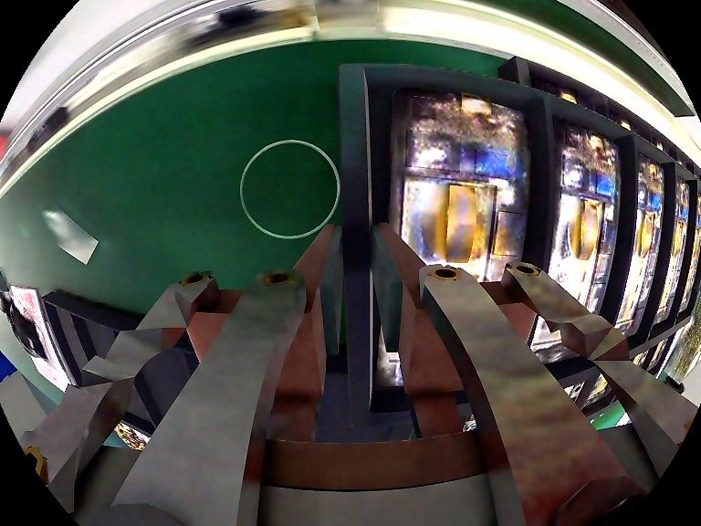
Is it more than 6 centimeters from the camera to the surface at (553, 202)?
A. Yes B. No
A
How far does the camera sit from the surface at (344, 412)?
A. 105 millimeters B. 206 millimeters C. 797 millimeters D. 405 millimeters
B
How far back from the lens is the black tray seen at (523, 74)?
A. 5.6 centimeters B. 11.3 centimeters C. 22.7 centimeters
B
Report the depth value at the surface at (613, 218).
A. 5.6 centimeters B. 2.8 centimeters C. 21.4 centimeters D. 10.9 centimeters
D
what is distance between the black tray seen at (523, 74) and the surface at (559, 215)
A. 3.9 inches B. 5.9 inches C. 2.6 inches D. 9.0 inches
A
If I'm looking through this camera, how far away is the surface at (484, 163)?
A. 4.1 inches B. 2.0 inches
A
